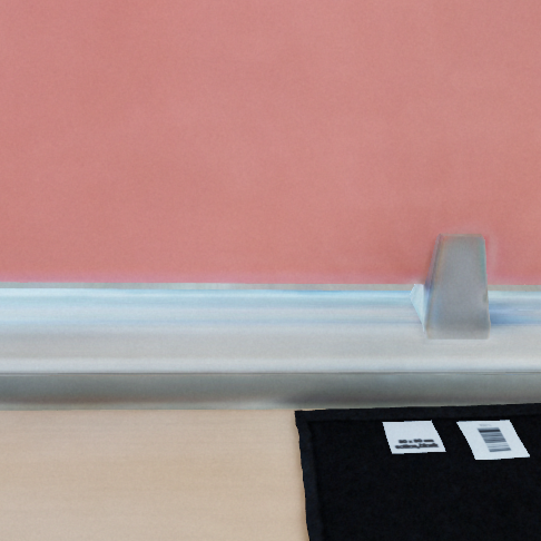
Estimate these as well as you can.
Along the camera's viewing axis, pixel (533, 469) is 52.9 cm out.
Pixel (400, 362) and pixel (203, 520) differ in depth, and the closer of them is pixel (203, 520).
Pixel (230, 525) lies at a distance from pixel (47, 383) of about 19.2 cm.
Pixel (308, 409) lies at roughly 59.4 cm from the camera.
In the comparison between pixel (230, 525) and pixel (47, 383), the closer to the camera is pixel (230, 525).
